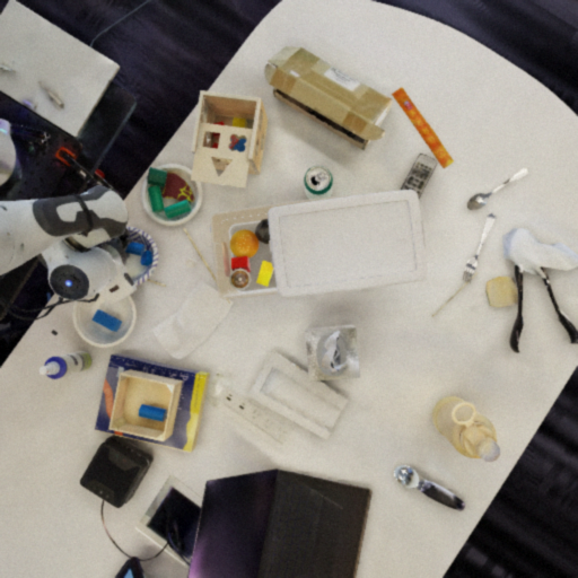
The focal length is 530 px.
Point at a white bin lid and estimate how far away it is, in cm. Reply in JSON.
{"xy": [299, 231], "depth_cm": 115.8}
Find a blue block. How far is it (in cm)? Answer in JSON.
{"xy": [111, 324], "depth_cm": 127.4}
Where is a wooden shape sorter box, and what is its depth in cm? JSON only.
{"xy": [222, 107], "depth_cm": 123.2}
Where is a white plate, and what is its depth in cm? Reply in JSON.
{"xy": [180, 219], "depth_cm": 129.0}
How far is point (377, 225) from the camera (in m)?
1.156
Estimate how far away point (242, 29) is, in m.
2.072
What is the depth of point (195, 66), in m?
2.082
